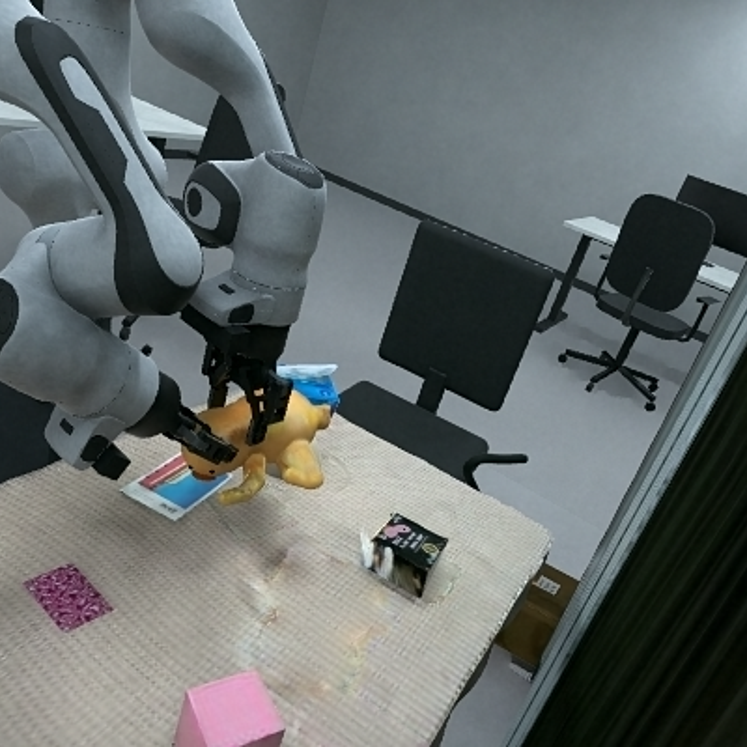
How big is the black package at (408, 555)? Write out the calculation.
Actual size ≈ 11.1 cm
Edge pixels: (362, 531), (434, 569)
Size in the image = √((434 − 362)² + (569 − 531)²) = 81 px
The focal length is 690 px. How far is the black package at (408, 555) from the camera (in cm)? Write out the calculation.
Depth = focal length × actual size / size in the image = 690 × 11.1 / 81 = 94.6 cm
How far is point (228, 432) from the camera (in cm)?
84.1
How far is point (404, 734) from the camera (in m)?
0.739
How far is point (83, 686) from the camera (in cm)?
68.0
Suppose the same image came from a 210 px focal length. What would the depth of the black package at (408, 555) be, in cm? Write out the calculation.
Depth = focal length × actual size / size in the image = 210 × 11.1 / 81 = 28.8 cm
